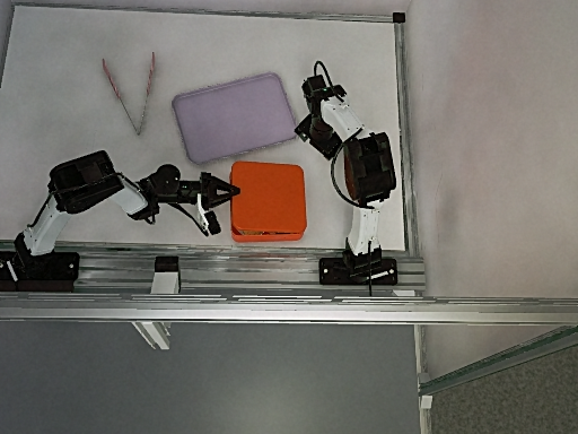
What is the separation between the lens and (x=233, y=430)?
1622 millimetres

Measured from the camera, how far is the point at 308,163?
184.7cm

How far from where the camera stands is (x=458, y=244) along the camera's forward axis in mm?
1487

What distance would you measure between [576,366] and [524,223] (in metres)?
1.59

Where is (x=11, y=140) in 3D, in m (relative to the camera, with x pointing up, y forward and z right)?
(0.203, 1.812, -0.738)

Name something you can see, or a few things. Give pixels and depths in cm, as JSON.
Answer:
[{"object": "orange box lid", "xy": [272, 188], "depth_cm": 173.7}, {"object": "purple tray", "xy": [245, 122], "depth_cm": 187.2}]

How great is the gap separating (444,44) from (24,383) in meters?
1.29

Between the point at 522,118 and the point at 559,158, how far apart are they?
16.2 centimetres

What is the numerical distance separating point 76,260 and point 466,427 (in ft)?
4.87

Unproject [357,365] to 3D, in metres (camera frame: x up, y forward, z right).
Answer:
(-0.369, 1.692, 0.170)

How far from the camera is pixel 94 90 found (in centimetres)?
187.6

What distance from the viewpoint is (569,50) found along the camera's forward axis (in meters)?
0.98

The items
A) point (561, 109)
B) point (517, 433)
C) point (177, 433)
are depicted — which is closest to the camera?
point (561, 109)

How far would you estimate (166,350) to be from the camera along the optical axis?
1.67 meters

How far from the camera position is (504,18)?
1.24 metres

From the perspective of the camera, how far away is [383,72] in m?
1.96

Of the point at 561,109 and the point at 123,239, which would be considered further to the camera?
the point at 123,239

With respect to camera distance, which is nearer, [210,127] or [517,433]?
[210,127]
